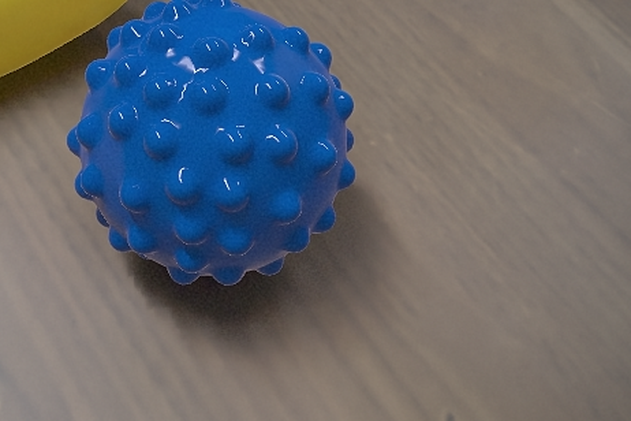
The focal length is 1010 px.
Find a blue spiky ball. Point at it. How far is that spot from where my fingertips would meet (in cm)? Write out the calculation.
Where the fingertips would meet: pixel (212, 406), depth ≈ 9.8 cm
Blue spiky ball: pixel (204, 156), depth ≈ 19.1 cm
Ahead = object depth - fingertip depth = 19.1 - 9.8 = 9.3 cm
Right of the fingertips ≈ -0.5 cm
Down from the fingertips ≈ -3.3 cm
Distance = √(ahead² + right² + down²) = √(9.3² + (-0.5)² + (-3.3)²) = 9.9 cm
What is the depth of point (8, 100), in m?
0.26
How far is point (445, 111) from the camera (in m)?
0.27
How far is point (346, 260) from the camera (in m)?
0.24
